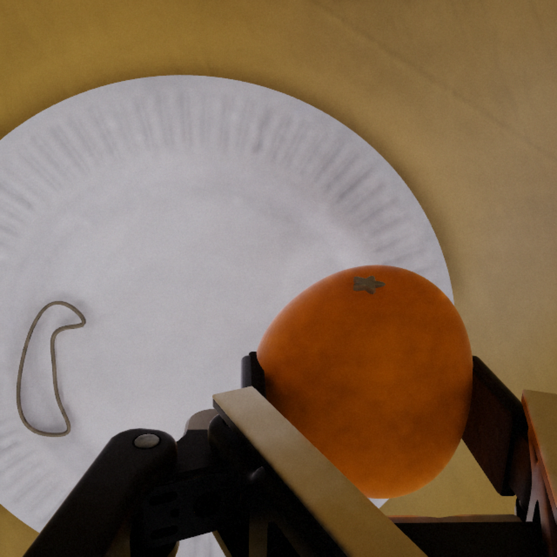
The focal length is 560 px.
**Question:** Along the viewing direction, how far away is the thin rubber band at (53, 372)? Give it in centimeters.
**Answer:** It's roughly 24.6 cm from the lens.

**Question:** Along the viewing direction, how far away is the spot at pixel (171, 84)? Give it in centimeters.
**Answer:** It's roughly 20.4 cm from the lens.

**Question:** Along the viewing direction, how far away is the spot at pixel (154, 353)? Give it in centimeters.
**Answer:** It's roughly 25.0 cm from the lens.

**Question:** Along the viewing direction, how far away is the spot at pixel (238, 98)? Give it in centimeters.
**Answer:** It's roughly 20.8 cm from the lens.

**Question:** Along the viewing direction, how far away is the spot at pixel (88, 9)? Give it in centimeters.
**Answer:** It's roughly 21.4 cm from the lens.

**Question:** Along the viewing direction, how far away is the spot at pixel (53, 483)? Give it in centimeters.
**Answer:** It's roughly 25.3 cm from the lens.

